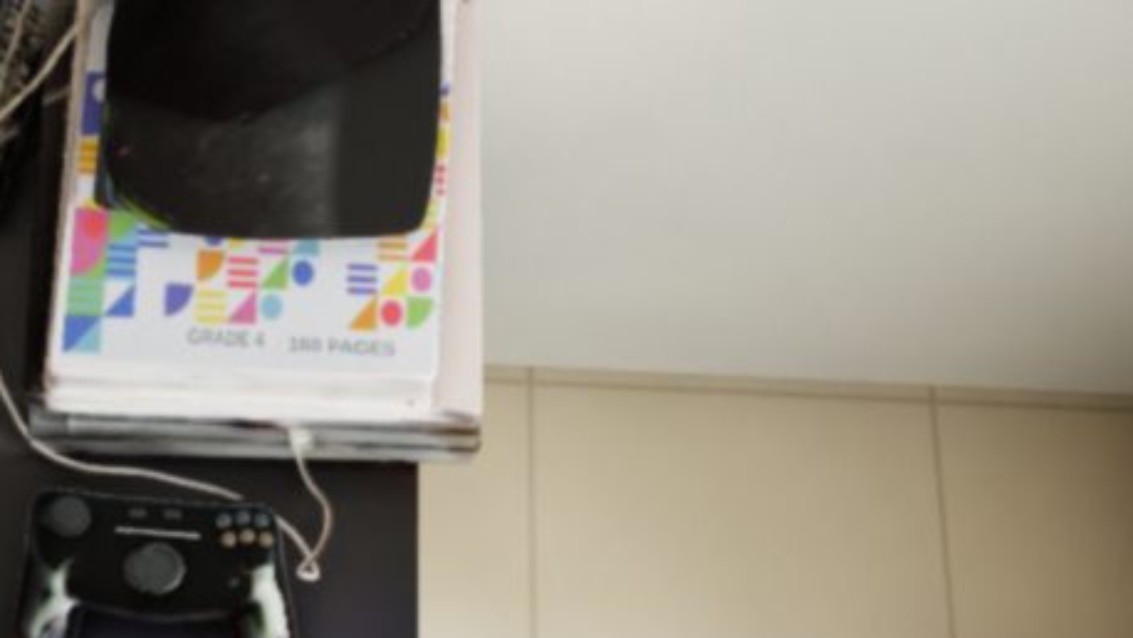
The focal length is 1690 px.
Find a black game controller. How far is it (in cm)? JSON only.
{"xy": [139, 560], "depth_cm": 96.2}
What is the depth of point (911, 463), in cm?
189.4
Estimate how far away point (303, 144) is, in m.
0.967
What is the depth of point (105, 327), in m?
0.939
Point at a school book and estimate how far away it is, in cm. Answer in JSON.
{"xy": [416, 399], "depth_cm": 96.6}
